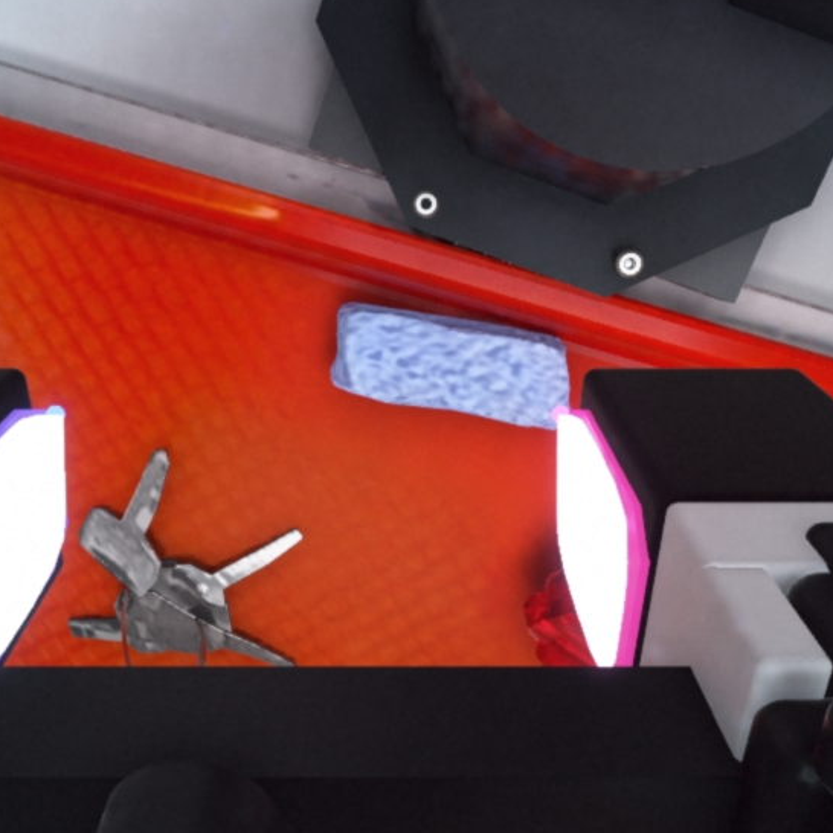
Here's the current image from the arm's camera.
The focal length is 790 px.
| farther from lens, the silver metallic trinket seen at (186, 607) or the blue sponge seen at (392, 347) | the silver metallic trinket |
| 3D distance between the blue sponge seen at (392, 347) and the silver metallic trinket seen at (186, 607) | 0.12 m |
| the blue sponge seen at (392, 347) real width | 0.03 m |
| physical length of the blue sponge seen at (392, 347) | 0.07 m |
